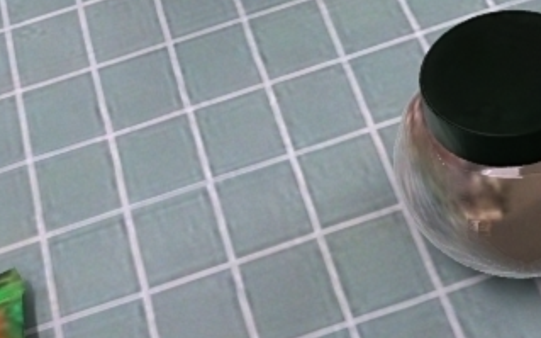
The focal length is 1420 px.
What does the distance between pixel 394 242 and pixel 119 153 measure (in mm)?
141

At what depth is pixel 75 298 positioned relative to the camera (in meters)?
0.606

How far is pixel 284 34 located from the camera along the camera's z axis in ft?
2.240

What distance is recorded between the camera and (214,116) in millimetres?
657

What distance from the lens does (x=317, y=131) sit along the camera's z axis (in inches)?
25.12

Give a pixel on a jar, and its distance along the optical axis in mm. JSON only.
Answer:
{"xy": [479, 225], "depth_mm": 520}

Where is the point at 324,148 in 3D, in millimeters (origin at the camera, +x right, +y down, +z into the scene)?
(24, -9, 631)

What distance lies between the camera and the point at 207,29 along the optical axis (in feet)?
2.284

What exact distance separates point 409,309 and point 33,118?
0.716 feet

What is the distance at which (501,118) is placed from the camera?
1.660 feet

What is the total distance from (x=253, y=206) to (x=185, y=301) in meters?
0.053

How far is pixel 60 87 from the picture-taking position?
69.1 cm

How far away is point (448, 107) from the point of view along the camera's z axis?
1.687 ft

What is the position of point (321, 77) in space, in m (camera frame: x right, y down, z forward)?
(0.024, -0.042, 0.659)

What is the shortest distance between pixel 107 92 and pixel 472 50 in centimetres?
21.6
